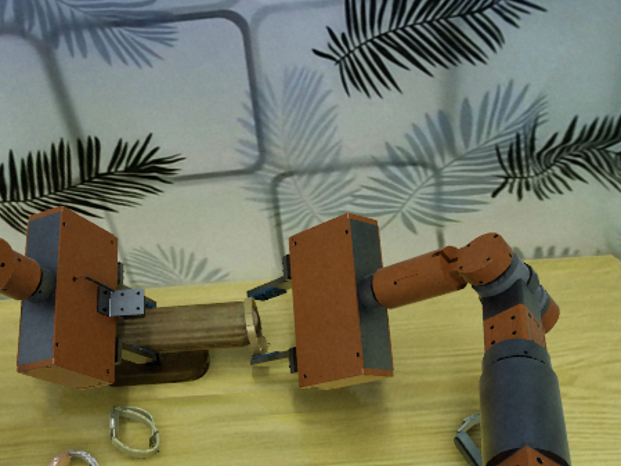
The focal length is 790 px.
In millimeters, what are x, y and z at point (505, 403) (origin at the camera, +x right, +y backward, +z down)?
(133, -547, 117)

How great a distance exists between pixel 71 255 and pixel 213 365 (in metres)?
0.24

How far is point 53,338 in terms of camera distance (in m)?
0.70

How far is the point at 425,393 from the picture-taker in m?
0.86

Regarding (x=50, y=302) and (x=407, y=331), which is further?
(x=407, y=331)

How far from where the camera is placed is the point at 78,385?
755 millimetres

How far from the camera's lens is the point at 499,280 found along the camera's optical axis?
2.186ft

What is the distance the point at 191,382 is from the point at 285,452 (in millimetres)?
142

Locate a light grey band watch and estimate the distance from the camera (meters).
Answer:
(468, 447), 0.795 meters

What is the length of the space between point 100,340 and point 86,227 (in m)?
0.11

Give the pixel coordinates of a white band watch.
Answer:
(60, 465)

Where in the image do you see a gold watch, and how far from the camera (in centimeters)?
(256, 347), 84.8 centimeters

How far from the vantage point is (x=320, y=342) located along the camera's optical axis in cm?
77.0

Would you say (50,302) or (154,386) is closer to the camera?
(50,302)

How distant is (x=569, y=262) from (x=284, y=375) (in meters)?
0.38

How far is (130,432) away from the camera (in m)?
0.85

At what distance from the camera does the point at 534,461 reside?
501mm

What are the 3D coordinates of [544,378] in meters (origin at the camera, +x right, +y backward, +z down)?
(0.165, -0.565, 0.103)

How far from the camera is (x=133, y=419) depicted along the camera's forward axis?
2.819 ft

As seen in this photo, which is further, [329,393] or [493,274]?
[329,393]
